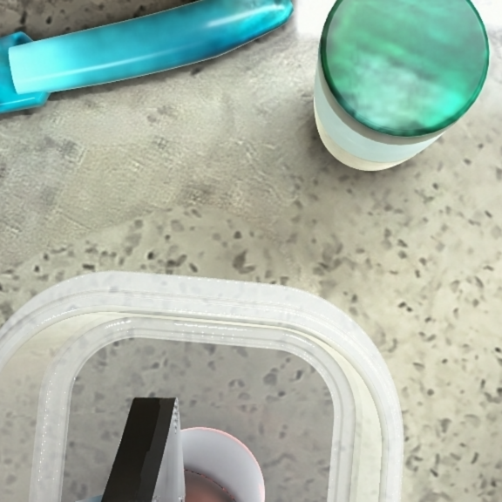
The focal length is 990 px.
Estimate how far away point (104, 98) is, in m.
0.349
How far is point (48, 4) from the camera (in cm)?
34.9
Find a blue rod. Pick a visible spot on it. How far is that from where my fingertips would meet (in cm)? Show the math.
Where the fingertips would meet: pixel (364, 427), depth: about 17.4 cm
Blue rod: pixel (59, 58), depth: about 33.6 cm
Ahead = object depth - fingertip depth = 33.6 - 17.4 = 16.2 cm
Right of the fingertips: about -9.7 cm
Down from the fingertips: about -9.6 cm
Straight-line distance = sqrt(ahead^2 + right^2 + down^2) = sqrt(16.2^2 + (-9.7)^2 + (-9.6)^2) = 21.2 cm
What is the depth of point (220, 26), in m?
0.337
